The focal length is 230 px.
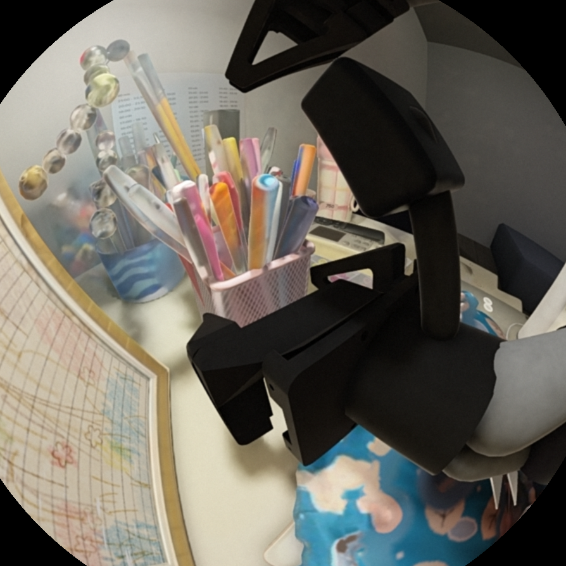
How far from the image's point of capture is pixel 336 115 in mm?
45

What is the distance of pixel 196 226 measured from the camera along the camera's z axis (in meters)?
0.103

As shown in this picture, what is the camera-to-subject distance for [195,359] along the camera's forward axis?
0.064 meters

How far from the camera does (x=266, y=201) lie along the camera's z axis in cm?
8.5

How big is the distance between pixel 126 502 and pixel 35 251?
14.5 centimetres

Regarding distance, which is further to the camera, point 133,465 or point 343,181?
point 343,181

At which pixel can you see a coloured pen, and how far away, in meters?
(263, 222), 0.096 meters

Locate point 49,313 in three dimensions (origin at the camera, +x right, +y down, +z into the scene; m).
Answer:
(-0.125, 0.015, 0.077)

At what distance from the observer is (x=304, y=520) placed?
0.243 feet

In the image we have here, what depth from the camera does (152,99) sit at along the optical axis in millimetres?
109

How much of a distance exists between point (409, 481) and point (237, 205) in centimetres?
20.4

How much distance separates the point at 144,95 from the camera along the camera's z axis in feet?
0.339

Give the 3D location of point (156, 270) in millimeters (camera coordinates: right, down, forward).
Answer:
(-143, -16, 232)

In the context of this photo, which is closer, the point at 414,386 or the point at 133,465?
the point at 414,386

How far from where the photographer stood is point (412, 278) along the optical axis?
9.0 cm

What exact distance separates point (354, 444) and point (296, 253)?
0.410ft

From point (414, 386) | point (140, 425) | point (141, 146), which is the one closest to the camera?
point (414, 386)
